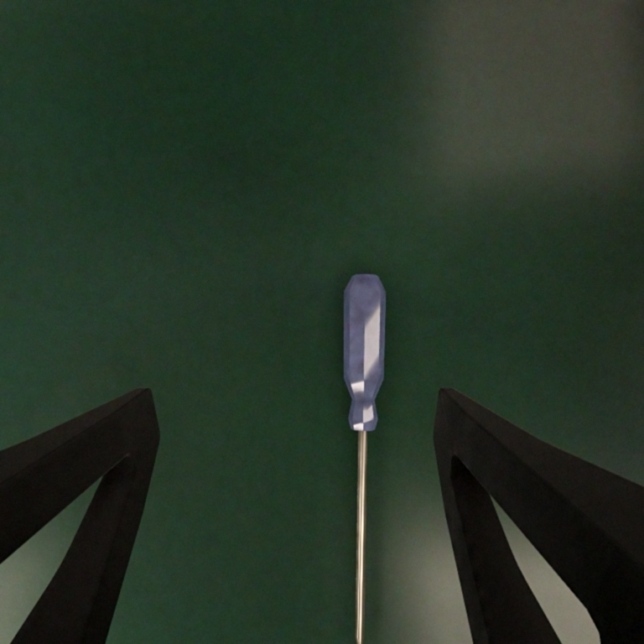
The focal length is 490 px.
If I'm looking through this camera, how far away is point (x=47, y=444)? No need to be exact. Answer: 7 cm
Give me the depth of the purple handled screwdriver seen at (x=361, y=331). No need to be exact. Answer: 18 cm
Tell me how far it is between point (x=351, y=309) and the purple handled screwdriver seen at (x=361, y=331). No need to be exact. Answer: 1 cm
